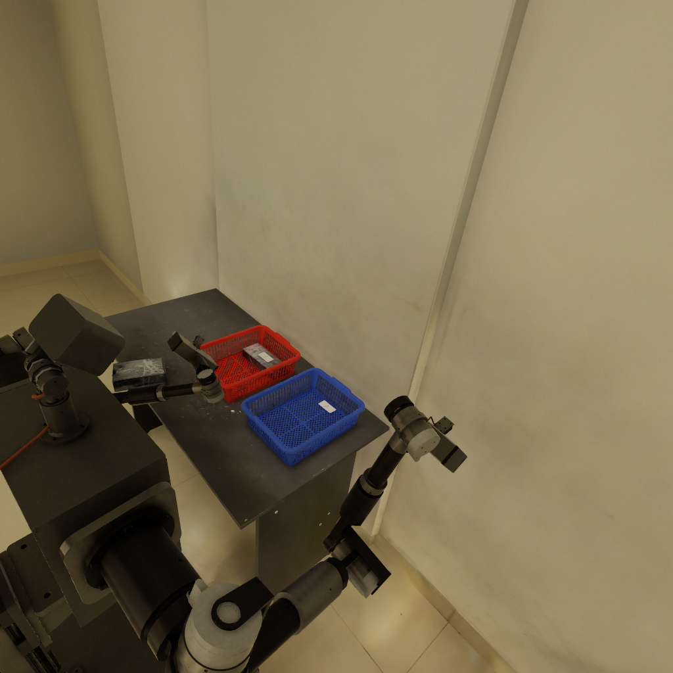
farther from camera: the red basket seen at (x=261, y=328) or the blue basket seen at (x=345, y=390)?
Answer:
The red basket is the more distant one.
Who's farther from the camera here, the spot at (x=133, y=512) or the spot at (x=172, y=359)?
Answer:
The spot at (x=172, y=359) sits farther back.
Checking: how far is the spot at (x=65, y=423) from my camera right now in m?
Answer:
Roughly 0.64 metres.
